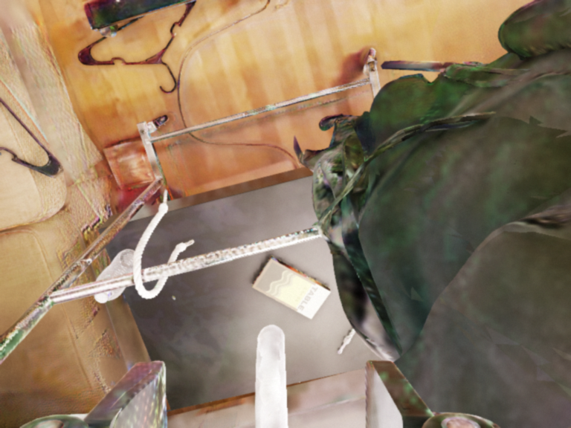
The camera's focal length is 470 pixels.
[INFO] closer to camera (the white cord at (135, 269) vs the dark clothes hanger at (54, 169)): the white cord
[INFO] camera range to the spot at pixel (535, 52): 51.2 centimeters
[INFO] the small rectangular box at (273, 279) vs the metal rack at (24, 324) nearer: the metal rack
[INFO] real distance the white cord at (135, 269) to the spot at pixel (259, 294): 52.8 centimeters
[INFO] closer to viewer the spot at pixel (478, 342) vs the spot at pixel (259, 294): the spot at pixel (478, 342)
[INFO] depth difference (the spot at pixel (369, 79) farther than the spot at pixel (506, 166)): 95.8 centimeters
